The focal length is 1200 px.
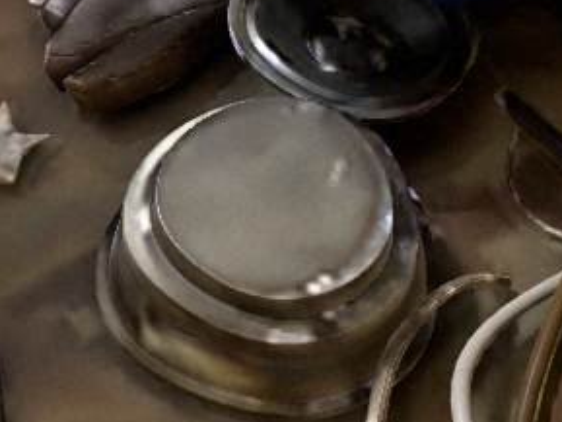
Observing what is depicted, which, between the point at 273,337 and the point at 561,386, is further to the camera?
the point at 561,386

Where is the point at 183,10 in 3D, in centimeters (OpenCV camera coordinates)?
(-2.3, -4.7, 28.7)

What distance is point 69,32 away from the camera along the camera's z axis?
0.282 meters

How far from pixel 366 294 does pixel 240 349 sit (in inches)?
1.07

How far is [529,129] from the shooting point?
10.76 inches

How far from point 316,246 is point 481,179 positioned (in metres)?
0.063

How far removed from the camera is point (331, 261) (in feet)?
0.756

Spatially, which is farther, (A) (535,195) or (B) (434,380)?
(A) (535,195)

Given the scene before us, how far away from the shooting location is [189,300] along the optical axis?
235 mm

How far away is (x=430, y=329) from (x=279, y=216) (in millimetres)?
45

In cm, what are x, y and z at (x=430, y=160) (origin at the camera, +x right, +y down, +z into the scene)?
(3.5, -1.2, 28.1)

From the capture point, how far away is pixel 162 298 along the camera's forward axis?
0.779ft

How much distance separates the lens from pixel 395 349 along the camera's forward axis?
238mm

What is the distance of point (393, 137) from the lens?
285 mm

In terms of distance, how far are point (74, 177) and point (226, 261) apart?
63mm

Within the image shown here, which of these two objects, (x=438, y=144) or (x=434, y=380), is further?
(x=438, y=144)

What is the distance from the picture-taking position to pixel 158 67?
0.281 meters

